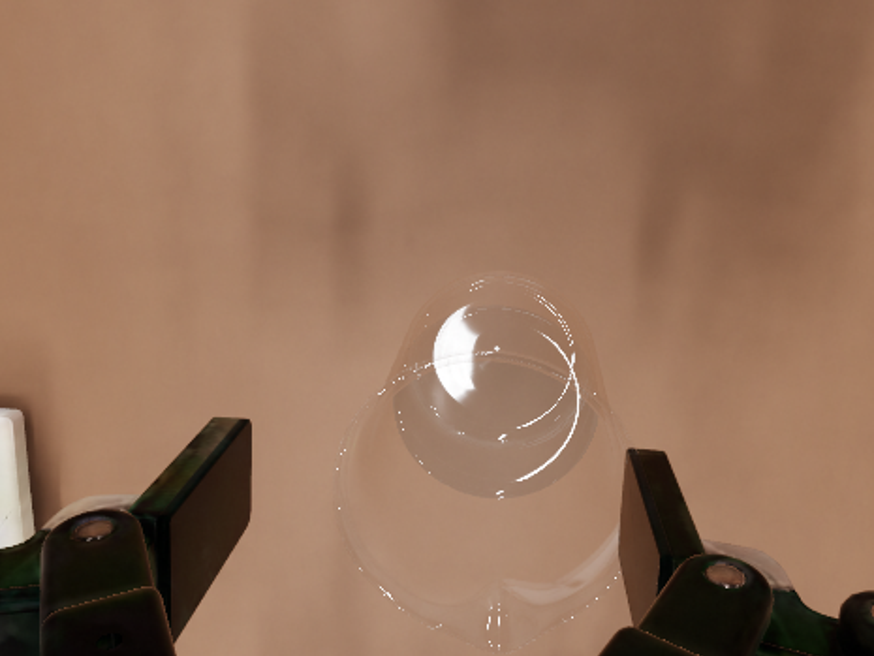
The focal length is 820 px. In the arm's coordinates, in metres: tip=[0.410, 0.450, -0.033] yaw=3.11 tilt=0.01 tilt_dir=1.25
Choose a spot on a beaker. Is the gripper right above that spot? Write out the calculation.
Beaker: pixel (523, 506)
Spot straight below the gripper: (453, 398)
Offset right in the image ≈ 0.019 m
Offset up in the image ≈ -0.022 m
Image right, in the arm's axes = (cos(yaw), sin(yaw)) = (cos(3.11), sin(3.11)) = (-1.000, 0.032)
Image up, in the arm's axes = (-sin(yaw), cos(yaw)) = (-0.032, -1.000)
Move = offset right × image right + offset up × image up = 0.019 × (-1.000, 0.032) + (-0.022) × (-0.032, -1.000) = (-0.018, 0.023) m
Goal = tip + move = (0.410, 0.450) + (-0.018, 0.023) = (0.392, 0.473) m
Length of the move = √((-0.018)² + 0.023²) = 0.029 m
Lined up (within 0.02 m)? 0.029 ≥ 0.02, so no
